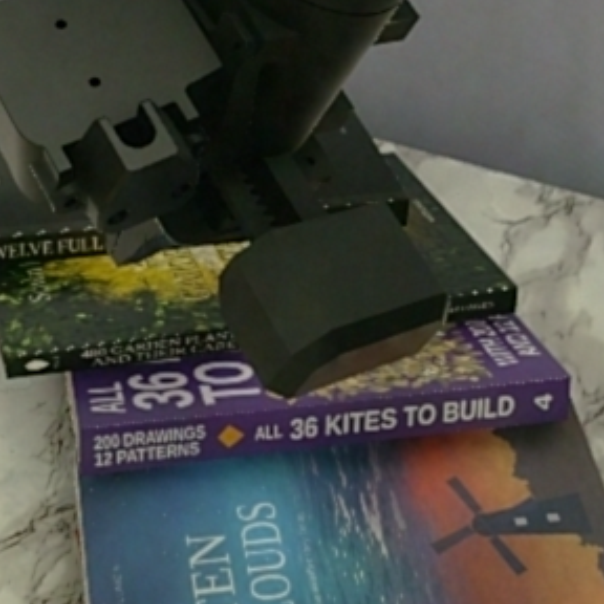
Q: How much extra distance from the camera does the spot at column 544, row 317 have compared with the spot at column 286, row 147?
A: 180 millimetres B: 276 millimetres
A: B
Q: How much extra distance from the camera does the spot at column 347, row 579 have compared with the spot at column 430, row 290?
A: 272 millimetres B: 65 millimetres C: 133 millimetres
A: C
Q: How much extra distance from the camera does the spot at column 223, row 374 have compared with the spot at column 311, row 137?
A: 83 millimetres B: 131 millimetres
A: B
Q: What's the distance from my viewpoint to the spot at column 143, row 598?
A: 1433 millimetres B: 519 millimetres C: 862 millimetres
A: B
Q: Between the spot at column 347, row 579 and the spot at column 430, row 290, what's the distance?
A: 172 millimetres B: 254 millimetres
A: A
